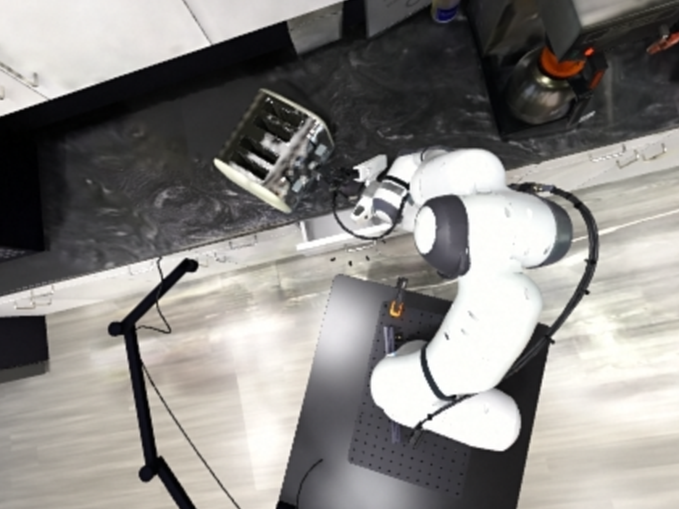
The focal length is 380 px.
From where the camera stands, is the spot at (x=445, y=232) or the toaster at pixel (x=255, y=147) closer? the spot at (x=445, y=232)
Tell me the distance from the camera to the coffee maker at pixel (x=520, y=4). approx. 96.6 centimetres
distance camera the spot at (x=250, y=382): approx. 195.6 centimetres
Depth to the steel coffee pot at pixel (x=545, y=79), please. approx. 100.8 centimetres
